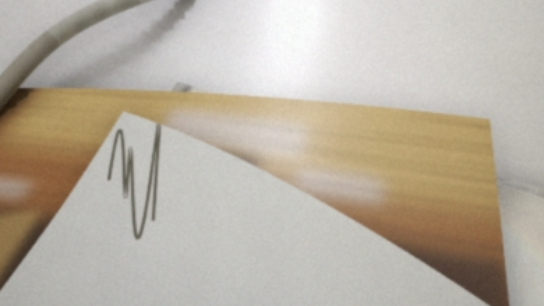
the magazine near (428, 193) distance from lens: 200 mm.
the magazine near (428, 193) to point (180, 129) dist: 97 mm.
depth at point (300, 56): 275 mm.
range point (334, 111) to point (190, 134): 59 mm.
